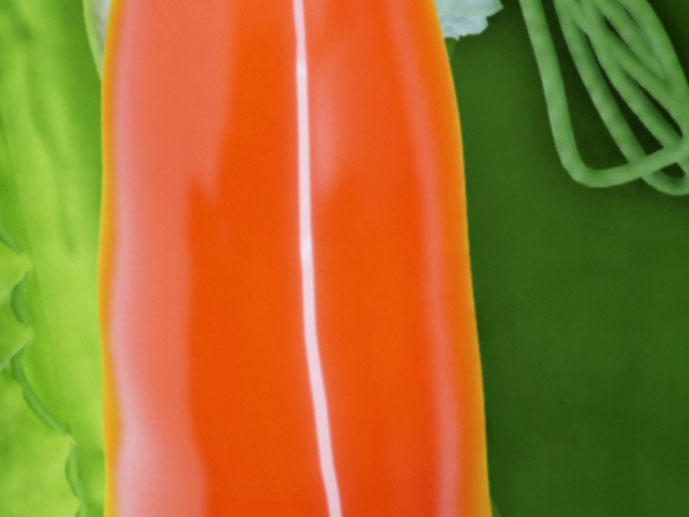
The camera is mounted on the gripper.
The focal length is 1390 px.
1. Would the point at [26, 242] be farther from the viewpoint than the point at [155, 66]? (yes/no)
yes
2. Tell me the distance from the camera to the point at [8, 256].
about 21.8 cm
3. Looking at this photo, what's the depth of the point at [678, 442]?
about 24.5 cm
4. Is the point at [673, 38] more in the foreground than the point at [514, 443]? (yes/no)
yes
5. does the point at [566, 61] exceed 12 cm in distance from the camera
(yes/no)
yes
